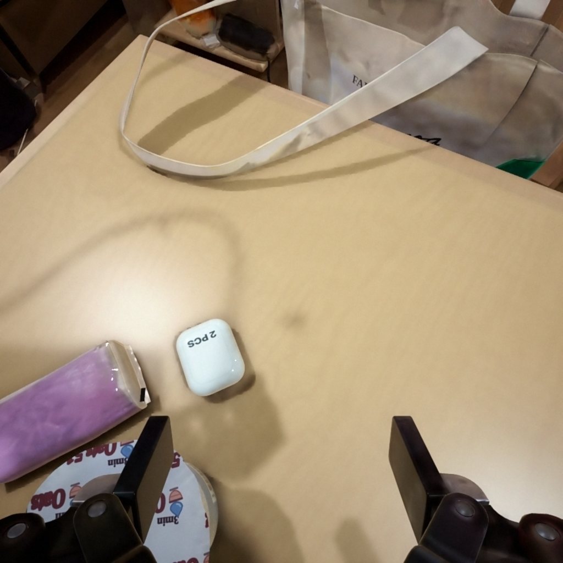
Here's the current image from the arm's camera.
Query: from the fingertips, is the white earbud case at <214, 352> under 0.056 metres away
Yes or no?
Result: no
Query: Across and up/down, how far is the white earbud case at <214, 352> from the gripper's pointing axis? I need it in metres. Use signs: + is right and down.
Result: -0.049, +0.033
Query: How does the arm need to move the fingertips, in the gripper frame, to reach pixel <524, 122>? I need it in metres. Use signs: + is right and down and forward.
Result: +0.234, -0.137, +0.258
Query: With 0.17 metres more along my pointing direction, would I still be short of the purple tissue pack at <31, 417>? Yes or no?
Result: no
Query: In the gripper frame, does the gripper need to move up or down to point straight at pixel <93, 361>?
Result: down
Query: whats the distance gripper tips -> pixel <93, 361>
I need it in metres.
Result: 0.186
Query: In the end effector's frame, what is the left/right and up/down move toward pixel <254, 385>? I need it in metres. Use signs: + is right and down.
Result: -0.021, +0.062
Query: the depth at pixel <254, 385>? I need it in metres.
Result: 0.291
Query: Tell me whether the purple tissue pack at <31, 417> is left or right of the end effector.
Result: left
